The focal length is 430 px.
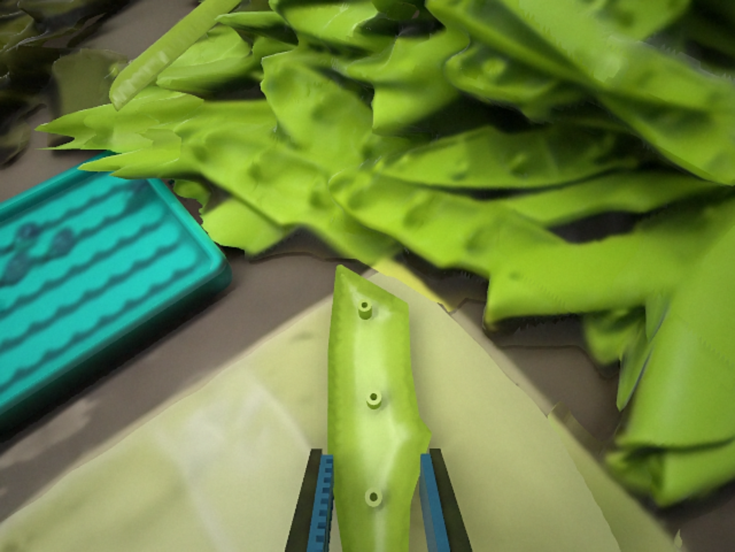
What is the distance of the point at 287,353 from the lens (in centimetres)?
17.6

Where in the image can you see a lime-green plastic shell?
(381, 432)

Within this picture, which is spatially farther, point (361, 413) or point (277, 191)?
point (277, 191)

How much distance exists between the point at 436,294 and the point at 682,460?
10.4 cm

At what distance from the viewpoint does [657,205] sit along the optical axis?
198 millimetres

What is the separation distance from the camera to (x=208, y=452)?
0.519ft

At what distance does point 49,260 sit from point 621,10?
0.895ft

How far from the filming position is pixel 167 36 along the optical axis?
0.640 feet

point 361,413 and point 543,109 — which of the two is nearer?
point 361,413

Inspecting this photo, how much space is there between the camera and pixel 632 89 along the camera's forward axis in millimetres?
168

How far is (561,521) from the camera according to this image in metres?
0.147

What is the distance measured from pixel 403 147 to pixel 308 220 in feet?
0.187

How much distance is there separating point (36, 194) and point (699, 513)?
0.303m

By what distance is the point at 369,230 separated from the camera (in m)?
0.200

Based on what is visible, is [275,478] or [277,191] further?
[277,191]

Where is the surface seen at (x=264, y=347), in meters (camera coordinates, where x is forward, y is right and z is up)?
(0.177, -0.043, -0.030)

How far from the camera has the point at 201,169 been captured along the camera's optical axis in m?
0.202

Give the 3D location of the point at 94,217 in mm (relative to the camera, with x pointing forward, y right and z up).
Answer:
(200, -128, 27)
